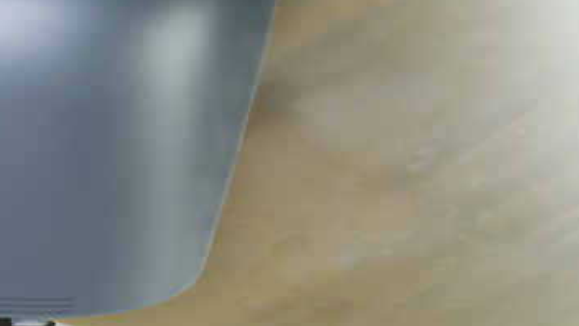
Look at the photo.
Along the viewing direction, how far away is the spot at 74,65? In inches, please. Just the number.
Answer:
4.6
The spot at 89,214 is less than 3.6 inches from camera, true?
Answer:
No.
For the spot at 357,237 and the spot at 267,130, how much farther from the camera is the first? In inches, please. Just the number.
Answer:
1.0
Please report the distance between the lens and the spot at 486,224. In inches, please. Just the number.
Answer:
7.0
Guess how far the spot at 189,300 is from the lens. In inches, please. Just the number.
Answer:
7.5
